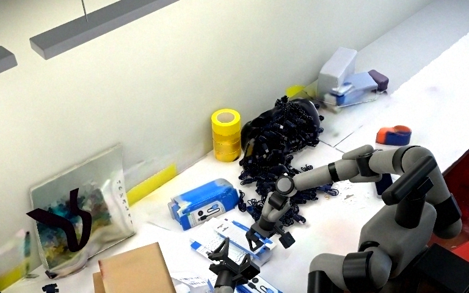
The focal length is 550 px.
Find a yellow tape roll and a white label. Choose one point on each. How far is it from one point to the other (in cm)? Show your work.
Yellow tape roll: at (226, 157), depth ≈ 232.2 cm
White label: at (195, 278), depth ≈ 185.8 cm
Difference across the image ≈ 41.3 cm
Depth difference = 232.2 − 185.8 = 46.4 cm
Straight-line distance = √(difference across the image² + depth difference²) = √(41.3² + 46.4²) = 62.1 cm
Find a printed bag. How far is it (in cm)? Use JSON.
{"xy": [67, 229], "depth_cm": 186.3}
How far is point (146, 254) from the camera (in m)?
1.796
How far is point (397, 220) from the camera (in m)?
1.314
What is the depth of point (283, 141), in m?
2.303
